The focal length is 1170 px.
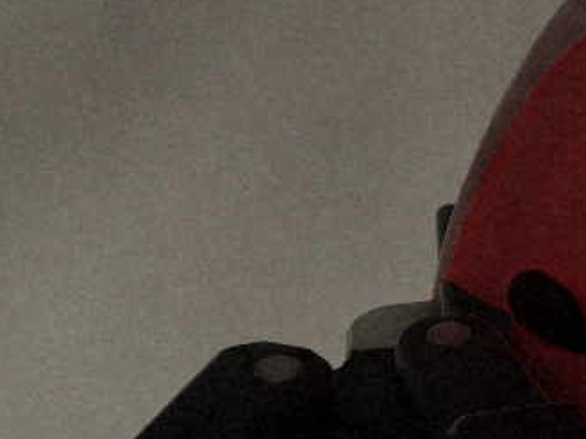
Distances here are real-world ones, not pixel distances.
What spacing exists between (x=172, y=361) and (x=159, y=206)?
1.54 inches

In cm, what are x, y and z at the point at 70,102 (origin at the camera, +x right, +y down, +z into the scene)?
(-4.7, -2.5, 25.5)

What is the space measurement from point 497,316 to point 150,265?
0.15m

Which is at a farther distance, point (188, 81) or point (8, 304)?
point (8, 304)

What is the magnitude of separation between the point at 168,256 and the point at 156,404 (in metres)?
0.04

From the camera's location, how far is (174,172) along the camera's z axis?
10.20 inches

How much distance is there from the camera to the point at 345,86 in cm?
24.9

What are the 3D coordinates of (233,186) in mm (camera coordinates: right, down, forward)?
(-13, -7, 259)

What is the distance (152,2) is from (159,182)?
4.0 centimetres

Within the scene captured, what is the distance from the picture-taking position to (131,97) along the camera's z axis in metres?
0.25

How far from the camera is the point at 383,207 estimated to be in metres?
0.26

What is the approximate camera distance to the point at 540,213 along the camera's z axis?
129 millimetres

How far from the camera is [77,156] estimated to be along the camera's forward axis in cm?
25.9

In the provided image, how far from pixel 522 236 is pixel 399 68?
12.1cm

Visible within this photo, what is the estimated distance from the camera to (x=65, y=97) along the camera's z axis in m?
0.25

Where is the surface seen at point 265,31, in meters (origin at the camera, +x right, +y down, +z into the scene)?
(-0.006, -0.039, 0.246)

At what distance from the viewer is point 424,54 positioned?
0.24 metres

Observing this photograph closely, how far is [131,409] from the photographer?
283 millimetres

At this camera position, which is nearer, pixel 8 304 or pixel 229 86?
pixel 229 86

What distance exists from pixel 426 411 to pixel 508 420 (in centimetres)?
1.4
